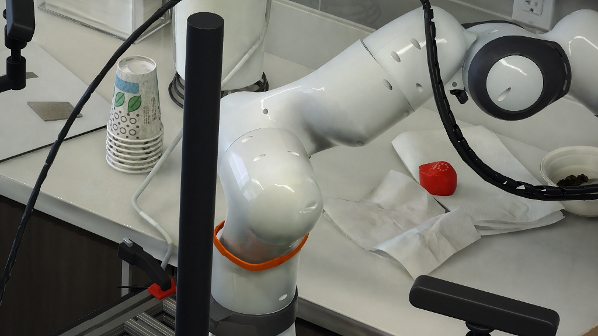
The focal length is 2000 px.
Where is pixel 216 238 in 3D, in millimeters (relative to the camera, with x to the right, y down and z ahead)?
(-103, 89, 2520)

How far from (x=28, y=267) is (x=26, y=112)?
0.857ft

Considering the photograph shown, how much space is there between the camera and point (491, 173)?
7.893ft

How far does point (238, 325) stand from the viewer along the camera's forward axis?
257.5cm

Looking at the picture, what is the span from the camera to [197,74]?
6.168ft

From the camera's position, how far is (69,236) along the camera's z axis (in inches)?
122.35

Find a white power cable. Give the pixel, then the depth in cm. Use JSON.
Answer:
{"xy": [134, 198], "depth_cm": 301.8}

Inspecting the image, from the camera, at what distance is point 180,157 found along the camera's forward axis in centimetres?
318.6

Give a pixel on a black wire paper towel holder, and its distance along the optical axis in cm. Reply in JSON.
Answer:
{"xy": [181, 96], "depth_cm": 330.8}

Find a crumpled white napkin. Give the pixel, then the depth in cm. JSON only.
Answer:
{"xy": [371, 221], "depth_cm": 305.5}

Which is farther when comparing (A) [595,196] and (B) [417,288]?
(A) [595,196]

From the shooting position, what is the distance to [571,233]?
306.8 centimetres

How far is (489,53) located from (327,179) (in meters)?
0.790

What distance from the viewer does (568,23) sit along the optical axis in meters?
2.472

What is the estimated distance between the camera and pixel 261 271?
2.535 meters

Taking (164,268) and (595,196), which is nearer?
(595,196)

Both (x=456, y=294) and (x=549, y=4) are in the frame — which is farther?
(x=549, y=4)

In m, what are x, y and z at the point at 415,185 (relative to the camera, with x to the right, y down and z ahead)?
(0.180, 0.027, 3.085)

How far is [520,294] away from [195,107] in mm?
1133

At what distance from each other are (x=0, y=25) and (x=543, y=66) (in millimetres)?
1394
